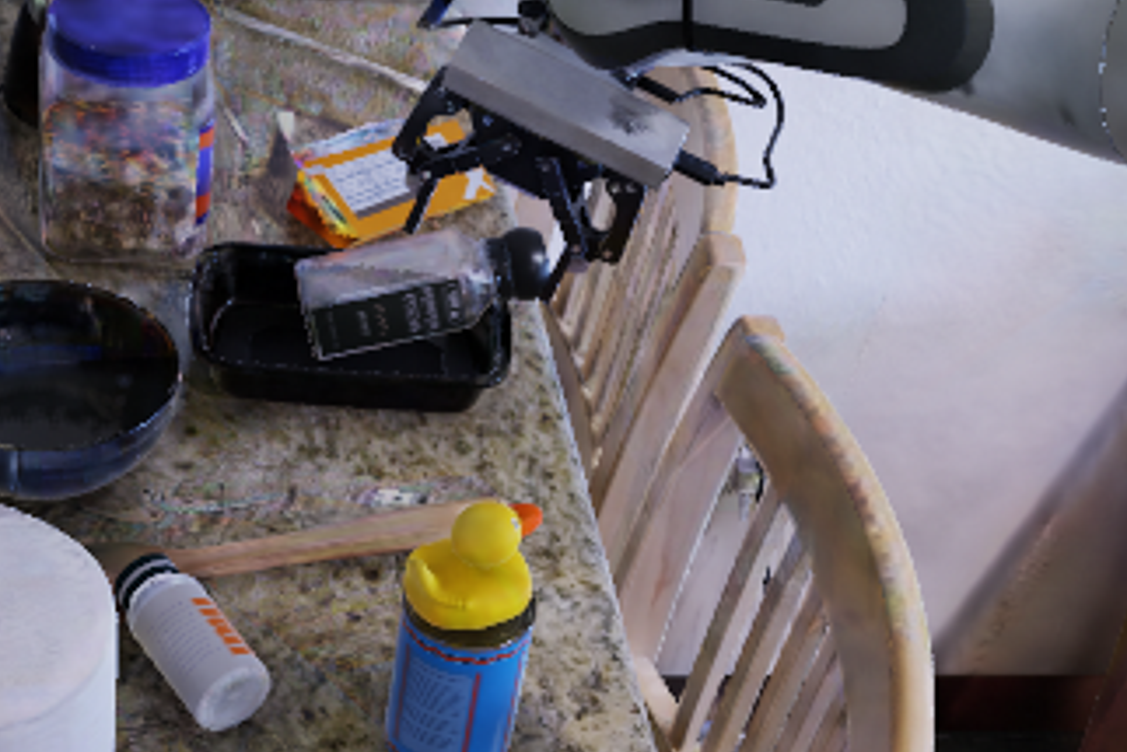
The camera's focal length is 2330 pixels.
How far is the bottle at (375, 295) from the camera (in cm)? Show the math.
Real size ≈ 13.3 cm
Edge pixels: (304, 311), (493, 270)
Size in the image = √((493 - 304)² + (311 - 270)²) = 193 px
Distance = focal length × real size / size in the image = 2330 × 13.3 / 193 = 160.6 cm
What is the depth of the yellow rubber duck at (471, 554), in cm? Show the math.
Real size ≈ 6.9 cm
Edge pixels: (464, 629), (477, 503)
Size in the image = √((477 - 464)² + (629 - 503)²) = 127 px
Distance = focal length × real size / size in the image = 2330 × 6.9 / 127 = 126.6 cm
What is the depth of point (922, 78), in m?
1.04
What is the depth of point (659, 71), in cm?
190.9
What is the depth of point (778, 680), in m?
1.55
